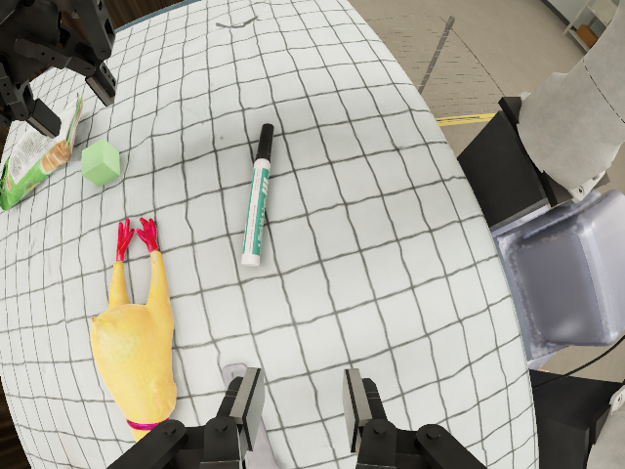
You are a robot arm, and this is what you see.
Q1. How much distance separates the camera from the green cube at (104,161)?
A1. 9.5 inches.

Q2. How far is the yellow rubber chicken at (140,366) from me, looking through this camera?
A2. 7.1 inches.

Q3. Which is more close to camera, the point at (520,260) or the marker at (258,213)?
A3. The marker at (258,213).

Q4. Along the viewing direction, how far away is the point at (586,73)?
A4. 6.7 inches.

Q5. depth from camera for the point at (43,220)
A5. 10.2 inches.

